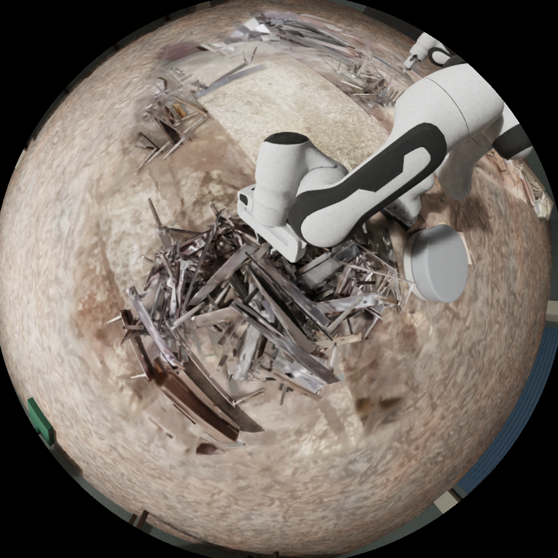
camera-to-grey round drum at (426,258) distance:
0.62 meters
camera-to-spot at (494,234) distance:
0.85 meters
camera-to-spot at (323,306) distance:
0.55 meters
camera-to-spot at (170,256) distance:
0.59 meters
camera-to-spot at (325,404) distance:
0.75 meters
